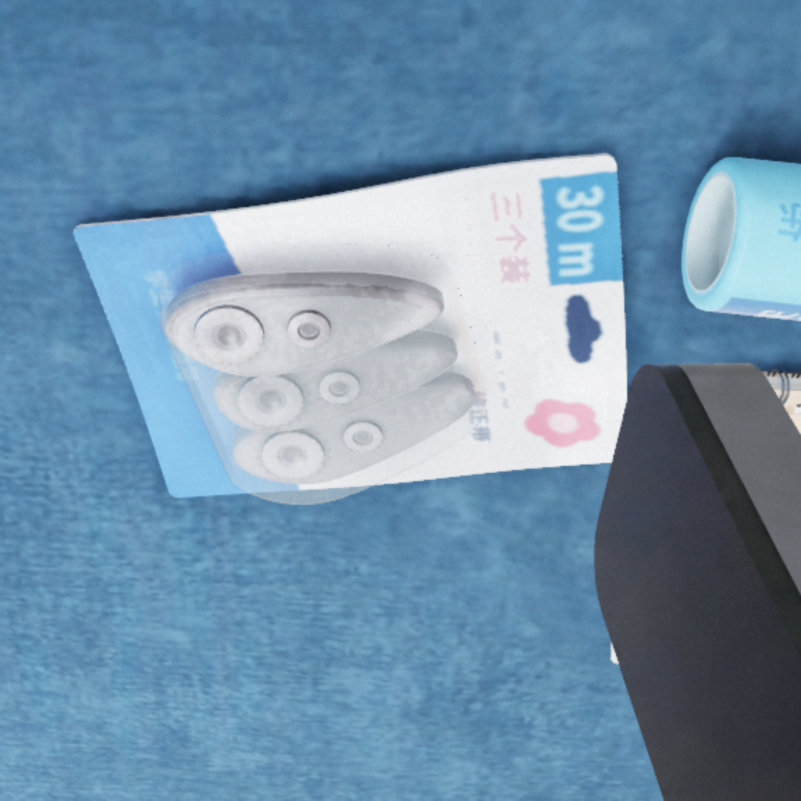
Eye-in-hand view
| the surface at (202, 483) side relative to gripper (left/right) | Left. |
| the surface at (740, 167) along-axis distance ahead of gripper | 249 millimeters. |
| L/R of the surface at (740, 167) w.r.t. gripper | Right. |
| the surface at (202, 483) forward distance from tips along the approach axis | 281 millimeters. |
